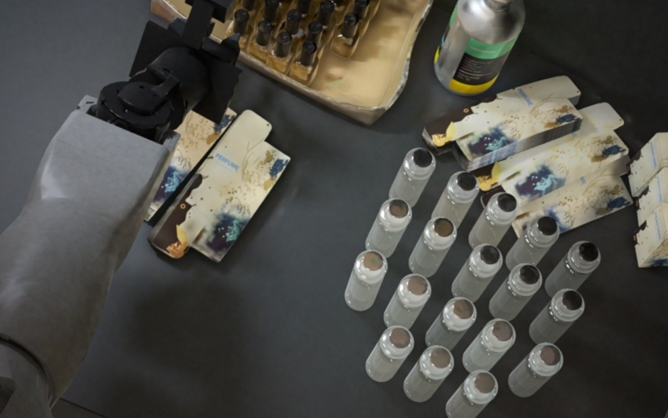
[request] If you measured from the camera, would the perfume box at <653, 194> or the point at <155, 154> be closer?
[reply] point at <155, 154>
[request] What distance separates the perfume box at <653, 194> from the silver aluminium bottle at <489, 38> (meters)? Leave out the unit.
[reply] 0.24
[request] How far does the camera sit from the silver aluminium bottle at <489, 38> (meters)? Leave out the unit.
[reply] 1.45
